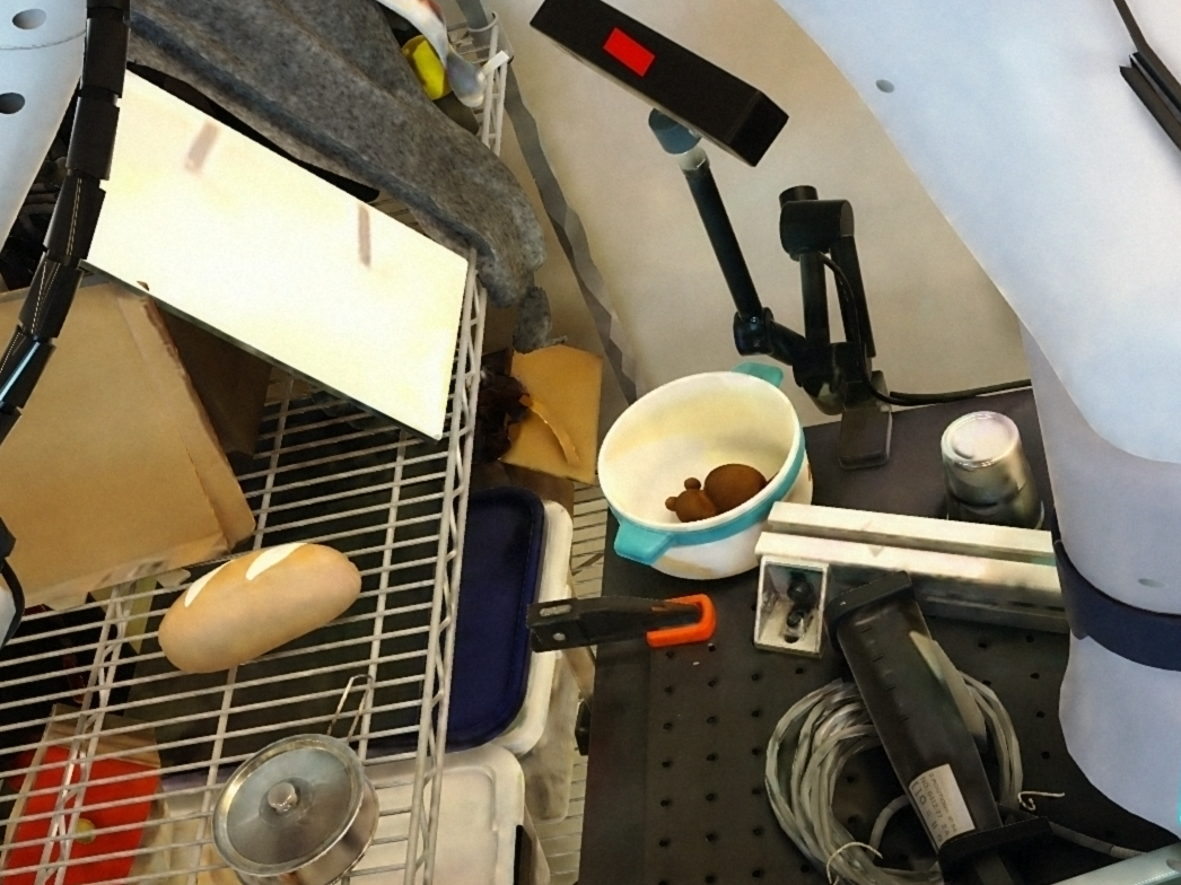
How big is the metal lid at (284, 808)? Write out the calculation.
Physical size ≈ 9.9 cm
Opposite edges: (228, 865), (348, 745)
Size in the image = √((348 - 228)² + (865 - 745)²) = 170 px
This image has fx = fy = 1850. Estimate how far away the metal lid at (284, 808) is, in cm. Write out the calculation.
Depth = focal length · physical size / size in the image = 1850 · 9.9 / 170 = 107.7 cm
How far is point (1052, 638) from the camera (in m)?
1.00
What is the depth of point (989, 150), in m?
0.57
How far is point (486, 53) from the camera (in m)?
1.70
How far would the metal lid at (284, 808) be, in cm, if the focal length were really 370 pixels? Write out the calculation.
Depth = focal length · physical size / size in the image = 370 · 9.9 / 170 = 21.5 cm
